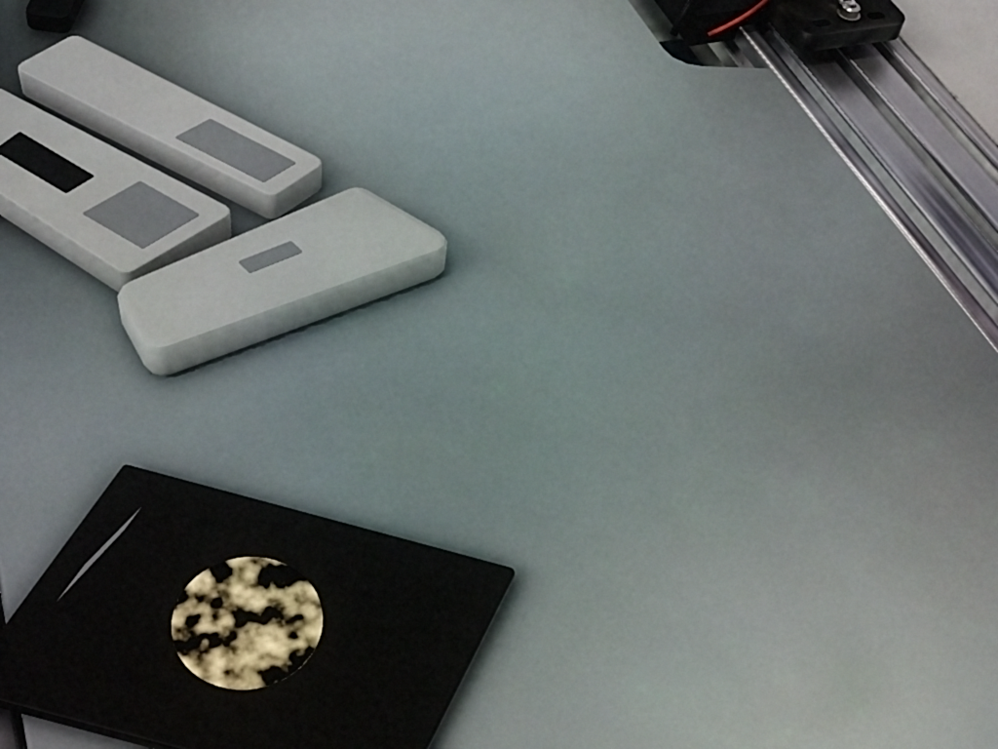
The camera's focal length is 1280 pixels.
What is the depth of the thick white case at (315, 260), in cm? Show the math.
Physical size: about 13.6 cm
Opposite edges: (126, 330), (421, 222)
Apparent size = sqrt((421 - 126)^2 + (330 - 222)^2) = 314 px
Depth = focal length * physical size / apparent size = 1280 * 13.6 / 314 = 55.4 cm
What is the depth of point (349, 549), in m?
0.473
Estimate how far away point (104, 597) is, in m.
0.449
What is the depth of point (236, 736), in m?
0.422
